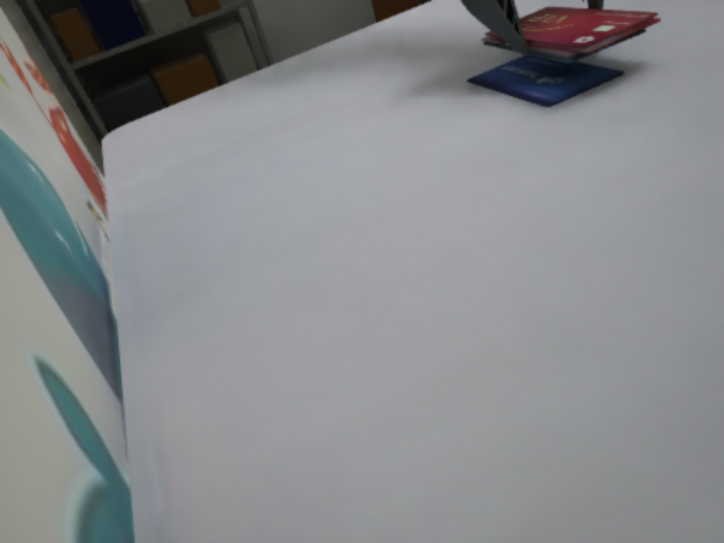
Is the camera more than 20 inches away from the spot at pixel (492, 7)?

No

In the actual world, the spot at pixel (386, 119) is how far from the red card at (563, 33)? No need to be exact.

About 5 inches

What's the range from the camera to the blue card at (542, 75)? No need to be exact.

About 13 inches

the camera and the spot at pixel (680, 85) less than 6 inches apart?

No

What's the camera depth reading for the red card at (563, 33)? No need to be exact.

About 12 inches

